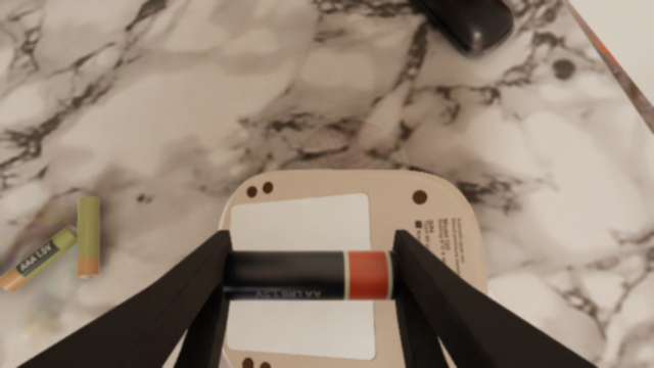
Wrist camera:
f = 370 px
Input: Report the depth value at the small green battery at pixel (10, 279). Use a full sentence.
Output: Looking through the camera, the small green battery at pixel (10, 279) is about 19.5 centimeters away.
Input: How big is the sideways gap from the hand to the small green battery at pixel (10, 279), and which way? Use a full sentence.
Output: The side-to-side move that centers the gripper on the small green battery at pixel (10, 279) is 16.0 centimeters to the left.
